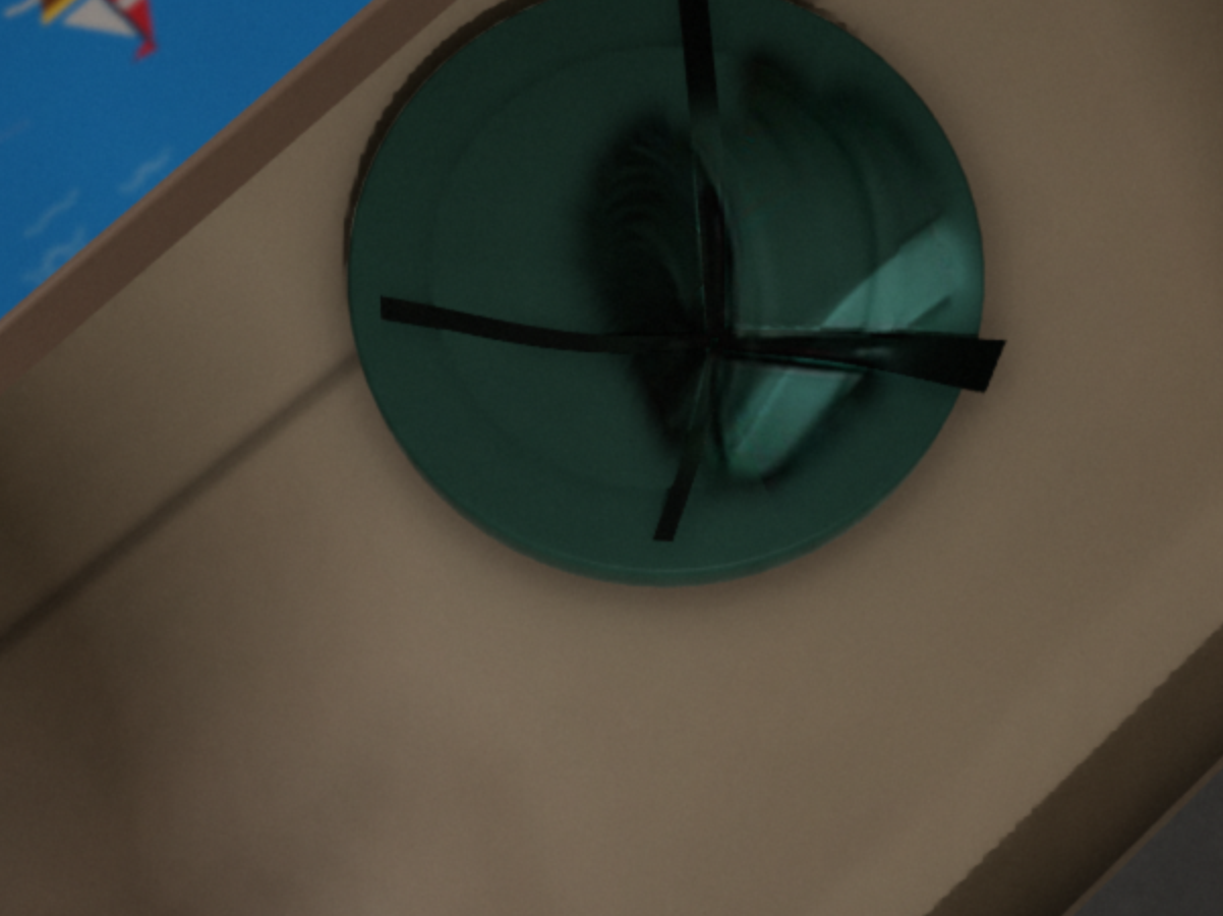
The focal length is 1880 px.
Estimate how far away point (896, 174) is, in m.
0.50
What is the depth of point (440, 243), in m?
0.49
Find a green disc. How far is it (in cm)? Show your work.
Position in the image: (654, 283)
Edge pixels: (366, 381), (968, 181)
Apparent size = √((968 − 366)² + (381 − 181)²) = 634 px
Actual size ≈ 16.7 cm
Distance = focal length × actual size / apparent size = 1880 × 16.7 / 634 = 49.5 cm
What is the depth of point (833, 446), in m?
0.48
